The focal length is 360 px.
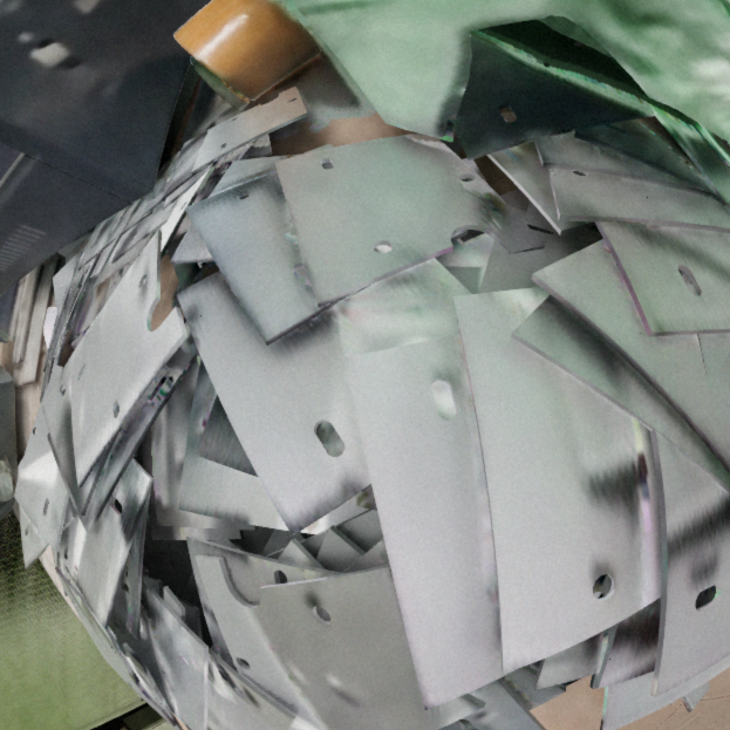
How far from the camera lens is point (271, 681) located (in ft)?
0.216

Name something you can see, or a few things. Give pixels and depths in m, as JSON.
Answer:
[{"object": "loose grey plate", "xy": [114, 527], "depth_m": 0.082}]

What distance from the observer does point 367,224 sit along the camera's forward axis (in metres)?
0.085

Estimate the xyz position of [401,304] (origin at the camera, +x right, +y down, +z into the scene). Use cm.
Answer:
(0.8, -1.3, 7.6)

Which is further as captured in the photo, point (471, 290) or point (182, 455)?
point (182, 455)

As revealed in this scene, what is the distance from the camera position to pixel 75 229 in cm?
17.4

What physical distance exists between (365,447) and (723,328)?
71mm

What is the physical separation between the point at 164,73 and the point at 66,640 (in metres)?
0.551

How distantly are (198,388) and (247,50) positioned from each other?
0.562 feet

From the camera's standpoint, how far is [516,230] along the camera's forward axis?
82 millimetres

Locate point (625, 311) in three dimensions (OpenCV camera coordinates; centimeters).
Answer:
(4.5, -0.9, 5.1)

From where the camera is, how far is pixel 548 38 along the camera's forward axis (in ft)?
0.234

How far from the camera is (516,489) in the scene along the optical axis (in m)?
0.052

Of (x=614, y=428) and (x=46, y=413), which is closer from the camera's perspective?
(x=614, y=428)

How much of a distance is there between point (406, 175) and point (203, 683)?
16.4cm

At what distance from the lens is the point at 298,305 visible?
7.5 cm

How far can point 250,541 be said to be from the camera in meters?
0.109

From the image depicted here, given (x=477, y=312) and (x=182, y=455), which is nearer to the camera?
(x=477, y=312)
